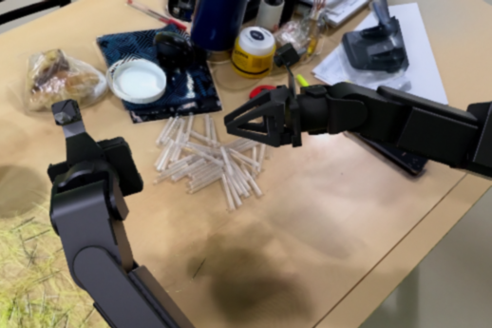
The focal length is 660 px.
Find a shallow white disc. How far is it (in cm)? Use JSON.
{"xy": [143, 83], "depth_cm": 123.4}
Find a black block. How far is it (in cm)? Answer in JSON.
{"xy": [369, 58], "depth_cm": 132.3}
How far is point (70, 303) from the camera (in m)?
0.937
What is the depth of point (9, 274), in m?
0.954
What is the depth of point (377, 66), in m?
1.323
